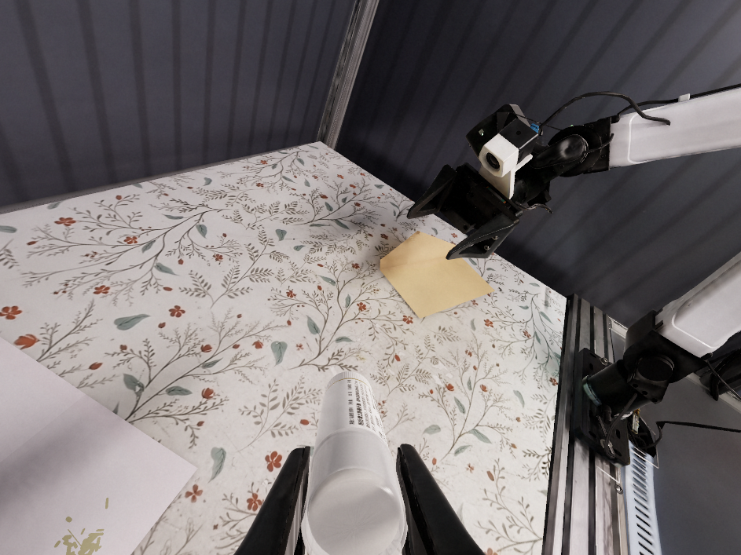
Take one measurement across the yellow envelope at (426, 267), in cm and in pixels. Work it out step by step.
Actual size ≈ 14.7 cm
Edge pixels: (405, 241), (457, 304)
Size in the image = √((457 − 405)² + (304 − 241)²) = 82 px
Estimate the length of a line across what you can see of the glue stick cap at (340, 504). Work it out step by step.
Actual size ≈ 2.3 cm
Edge pixels: (303, 510), (402, 496)
Size in the image = √((402 − 303)² + (510 − 496)²) = 100 px
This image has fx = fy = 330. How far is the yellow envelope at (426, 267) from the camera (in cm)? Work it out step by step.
Depth = focal length × actual size / size in the image = 330 × 14.7 / 82 = 59.2 cm
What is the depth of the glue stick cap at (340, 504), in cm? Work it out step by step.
Depth = focal length × actual size / size in the image = 330 × 2.3 / 100 = 7.6 cm
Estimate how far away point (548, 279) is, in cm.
77.3
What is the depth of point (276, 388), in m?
0.36
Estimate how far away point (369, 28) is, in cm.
72.3
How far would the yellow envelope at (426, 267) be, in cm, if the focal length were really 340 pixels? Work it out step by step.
Depth = focal length × actual size / size in the image = 340 × 14.7 / 82 = 61.0 cm
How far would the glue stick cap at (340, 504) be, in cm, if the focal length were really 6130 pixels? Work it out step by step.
Depth = focal length × actual size / size in the image = 6130 × 2.3 / 100 = 141.0 cm
